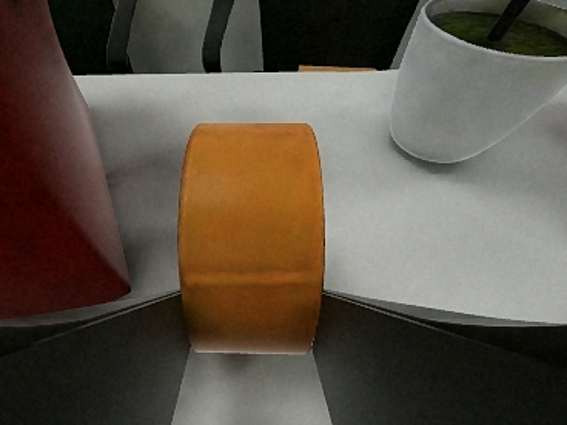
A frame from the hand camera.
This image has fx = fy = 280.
Which object, the green plant @ (484,59) or the orange tape roll @ (271,236), has more distance to the camera? Format: JSON
Answer: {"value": "green plant"}
Which object, pixel (543,110) or pixel (36,62), has more distance to the camera? Format: JSON
Answer: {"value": "pixel (543,110)"}
Which object, pixel (134,213) or pixel (367,16), has more distance to the camera? Format: JSON
Answer: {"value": "pixel (367,16)"}
Which object, pixel (350,76) or pixel (560,288), has more distance to the camera? Format: JSON
Answer: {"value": "pixel (350,76)"}
